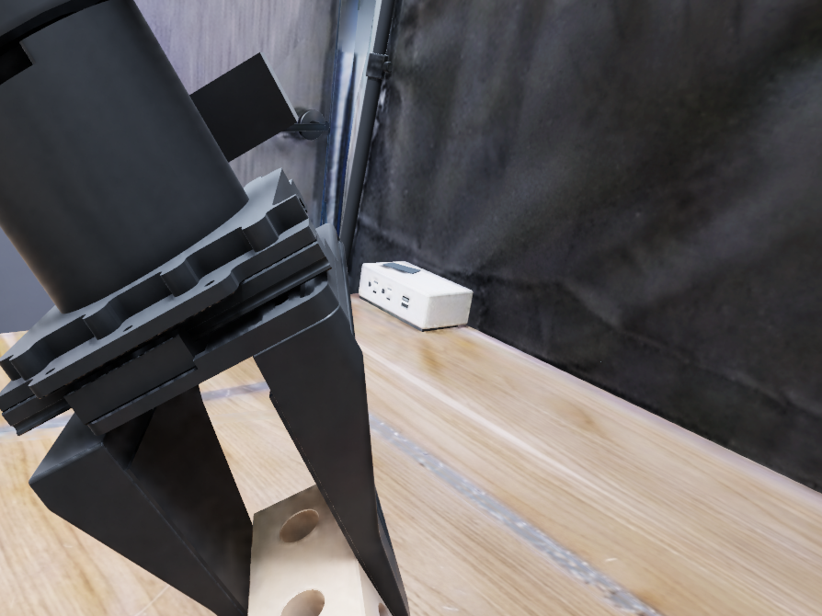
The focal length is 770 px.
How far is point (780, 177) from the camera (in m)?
0.635
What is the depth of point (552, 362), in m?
0.880
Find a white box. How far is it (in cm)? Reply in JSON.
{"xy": [452, 302], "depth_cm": 91.3}
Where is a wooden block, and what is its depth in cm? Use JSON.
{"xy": [292, 580], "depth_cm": 18.1}
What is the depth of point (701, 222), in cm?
69.9
